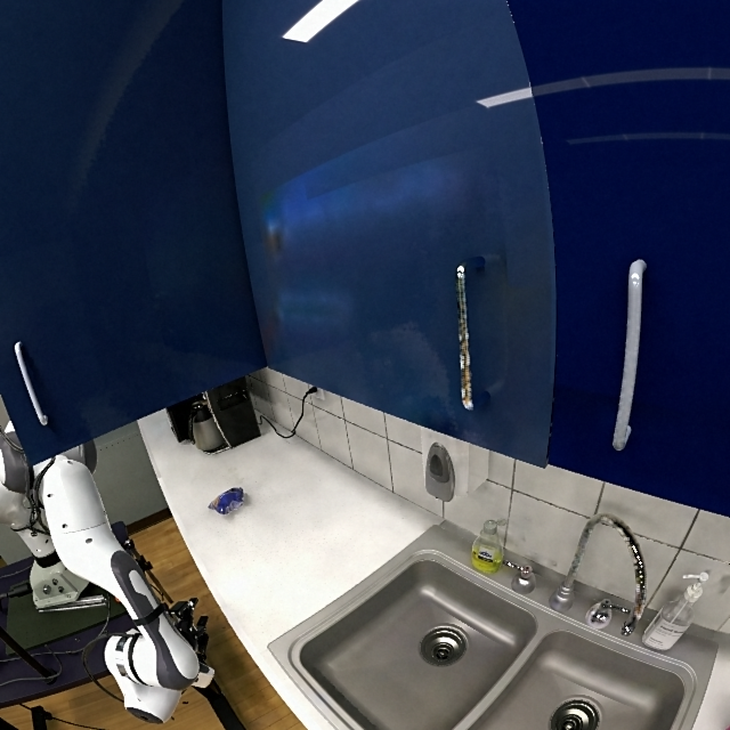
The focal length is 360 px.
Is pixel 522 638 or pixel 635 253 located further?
pixel 522 638

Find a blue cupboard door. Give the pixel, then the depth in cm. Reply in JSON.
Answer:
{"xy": [361, 224], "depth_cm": 31.2}

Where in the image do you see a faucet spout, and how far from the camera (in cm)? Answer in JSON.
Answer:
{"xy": [634, 549], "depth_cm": 36.2}

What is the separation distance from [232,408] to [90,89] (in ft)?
4.29

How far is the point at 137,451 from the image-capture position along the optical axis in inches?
81.65

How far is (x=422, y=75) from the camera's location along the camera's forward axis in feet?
0.68

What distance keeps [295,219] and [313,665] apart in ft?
2.90

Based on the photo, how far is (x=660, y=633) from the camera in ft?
1.24

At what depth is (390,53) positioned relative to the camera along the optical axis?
0.21 meters

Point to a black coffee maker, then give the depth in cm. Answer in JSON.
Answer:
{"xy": [230, 402], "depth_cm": 145.8}

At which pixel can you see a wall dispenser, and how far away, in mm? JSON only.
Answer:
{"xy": [444, 468], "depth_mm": 719}

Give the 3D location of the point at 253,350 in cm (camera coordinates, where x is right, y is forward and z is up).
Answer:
(-18.0, 56.6, 2.3)

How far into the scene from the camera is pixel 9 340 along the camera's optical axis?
0.29m

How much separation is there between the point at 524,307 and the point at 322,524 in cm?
95.0

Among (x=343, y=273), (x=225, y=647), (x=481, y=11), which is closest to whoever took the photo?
(x=481, y=11)

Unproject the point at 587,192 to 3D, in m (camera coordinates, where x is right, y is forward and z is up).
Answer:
(0.127, 0.162, 0.099)

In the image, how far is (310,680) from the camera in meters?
0.52

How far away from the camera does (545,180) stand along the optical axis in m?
0.18

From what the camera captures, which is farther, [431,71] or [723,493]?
[431,71]

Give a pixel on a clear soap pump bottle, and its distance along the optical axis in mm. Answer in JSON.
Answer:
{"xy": [656, 632], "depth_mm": 387}

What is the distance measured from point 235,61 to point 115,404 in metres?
0.54

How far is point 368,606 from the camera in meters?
0.72

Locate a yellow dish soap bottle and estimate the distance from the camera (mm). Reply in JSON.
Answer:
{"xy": [493, 550], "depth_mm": 694}
